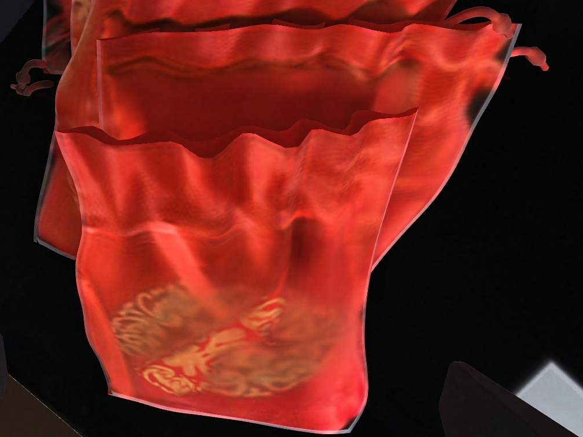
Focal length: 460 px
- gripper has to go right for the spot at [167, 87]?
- No
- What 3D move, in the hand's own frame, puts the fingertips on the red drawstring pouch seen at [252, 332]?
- Move the gripper 0.006 metres to the right, 0.026 metres down and 0.043 metres forward.
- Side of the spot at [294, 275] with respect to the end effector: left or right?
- Right for the spot at [294, 275].
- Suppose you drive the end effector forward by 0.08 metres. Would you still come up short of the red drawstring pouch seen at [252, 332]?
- No
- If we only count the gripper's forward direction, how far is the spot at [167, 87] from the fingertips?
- 0.043 metres in the pointing direction.
